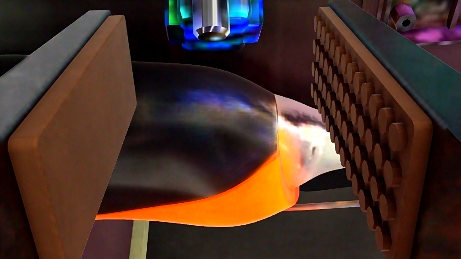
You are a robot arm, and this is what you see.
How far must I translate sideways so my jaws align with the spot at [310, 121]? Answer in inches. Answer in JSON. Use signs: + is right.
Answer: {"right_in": 1.1}
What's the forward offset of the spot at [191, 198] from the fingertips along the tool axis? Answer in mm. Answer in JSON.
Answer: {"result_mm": 18}
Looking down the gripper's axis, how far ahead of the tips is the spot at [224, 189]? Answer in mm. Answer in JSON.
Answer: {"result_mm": 19}
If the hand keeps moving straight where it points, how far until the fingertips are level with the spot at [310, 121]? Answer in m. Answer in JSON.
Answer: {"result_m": 0.042}
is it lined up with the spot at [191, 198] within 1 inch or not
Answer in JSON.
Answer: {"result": false}
